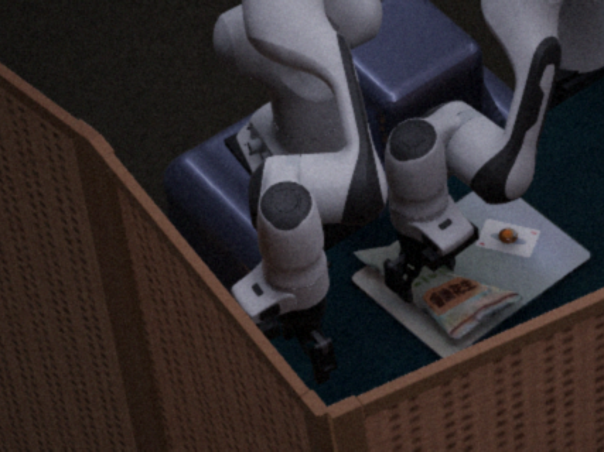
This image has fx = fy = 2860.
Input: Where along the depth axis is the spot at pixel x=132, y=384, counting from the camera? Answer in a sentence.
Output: Measured from the camera, the spot at pixel x=132, y=384 is 3.59 m away.
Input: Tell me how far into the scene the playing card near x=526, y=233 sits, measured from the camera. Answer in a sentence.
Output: Measured from the camera, the playing card near x=526, y=233 is 4.41 m away.
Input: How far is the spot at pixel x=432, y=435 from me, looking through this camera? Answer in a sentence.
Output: The distance from the camera to the spot at pixel x=432, y=435 is 3.07 m.
